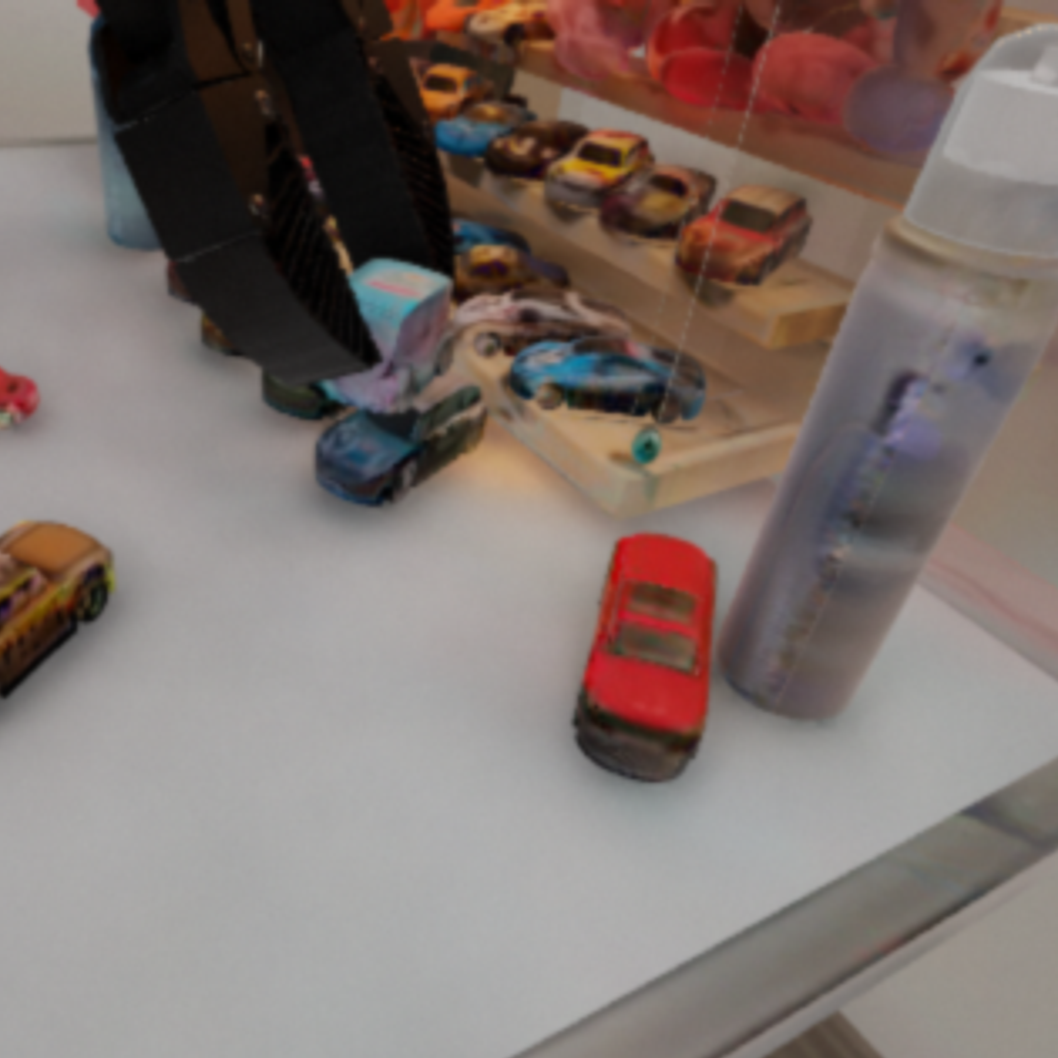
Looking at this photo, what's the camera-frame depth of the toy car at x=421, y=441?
28.2 cm
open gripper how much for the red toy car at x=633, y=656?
2.7 cm
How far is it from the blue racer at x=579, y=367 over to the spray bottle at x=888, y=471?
13.4 cm
